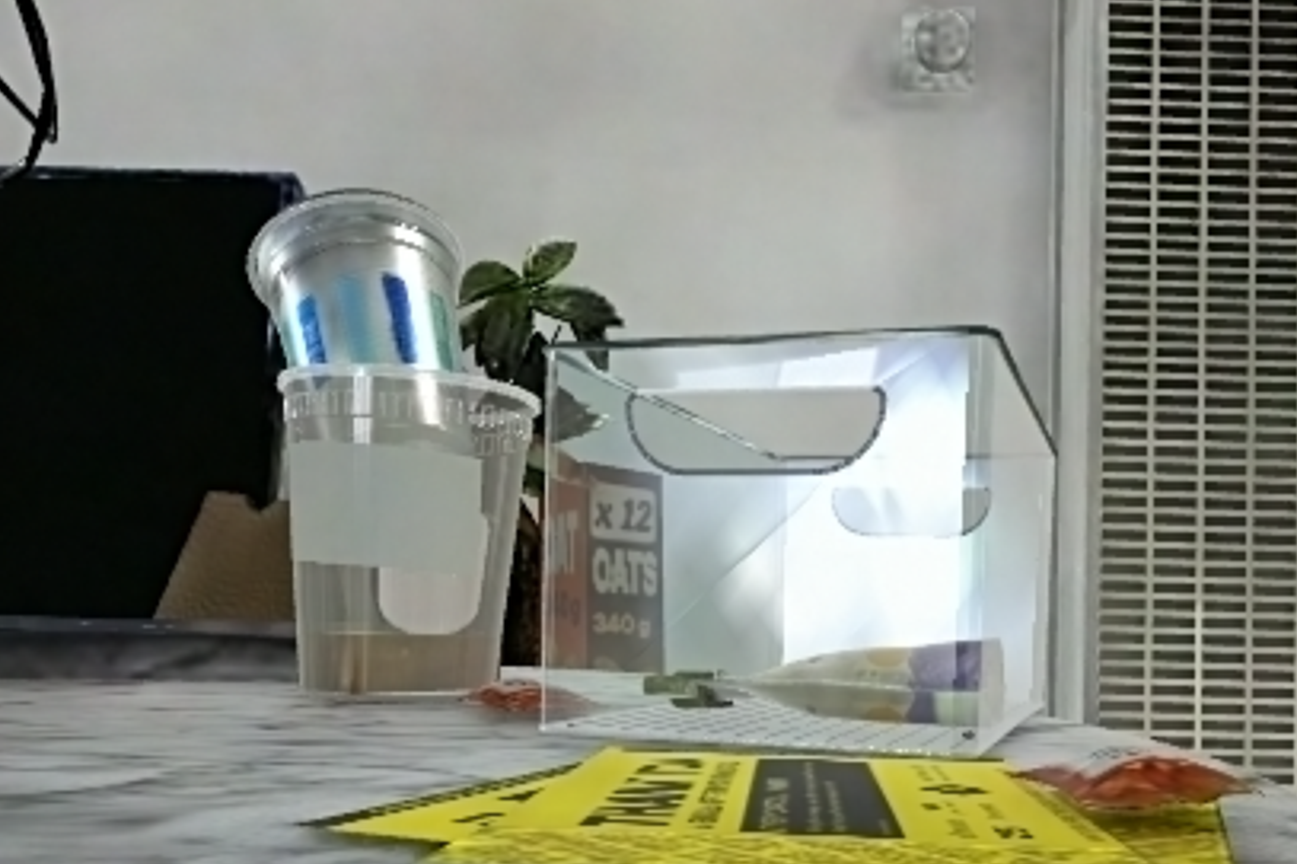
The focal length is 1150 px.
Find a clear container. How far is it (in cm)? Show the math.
Position in the image: (686, 530)
Endpoints: (796, 748), (800, 332)
Size in pixels = √((800 - 796)² + (748 - 332)²) = 416 px
Physical size ≈ 12.6 cm
Distance = focal length · physical size / size in pixels = 1150 · 12.6 / 416 = 34.8 cm
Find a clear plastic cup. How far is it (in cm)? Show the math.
Position in the image: (406, 518)
Endpoints: (409, 366), (409, 701)
Size in pixels = 701 - 366 = 335 px
Physical size ≈ 14.1 cm
Distance = focal length · physical size / size in pixels = 1150 · 14.1 / 335 = 48.4 cm
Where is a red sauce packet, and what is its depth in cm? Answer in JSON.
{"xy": [1088, 773], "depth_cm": 23.1}
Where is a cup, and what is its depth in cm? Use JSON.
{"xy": [390, 298], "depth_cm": 51.2}
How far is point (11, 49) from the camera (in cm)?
139.6
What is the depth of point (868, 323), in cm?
140.9
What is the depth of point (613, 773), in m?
0.25
